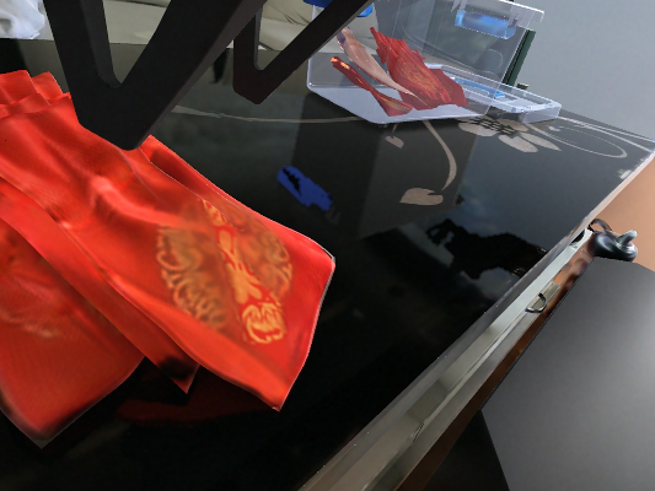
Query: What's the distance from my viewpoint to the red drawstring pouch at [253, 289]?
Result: 6.3 in
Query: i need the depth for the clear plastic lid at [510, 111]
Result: 23.2 in
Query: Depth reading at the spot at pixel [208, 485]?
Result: 4.6 in
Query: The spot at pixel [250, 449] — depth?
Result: 5.1 in
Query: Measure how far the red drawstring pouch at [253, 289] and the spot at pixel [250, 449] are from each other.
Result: 2.3 in
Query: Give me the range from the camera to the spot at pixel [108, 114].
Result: 3.7 in
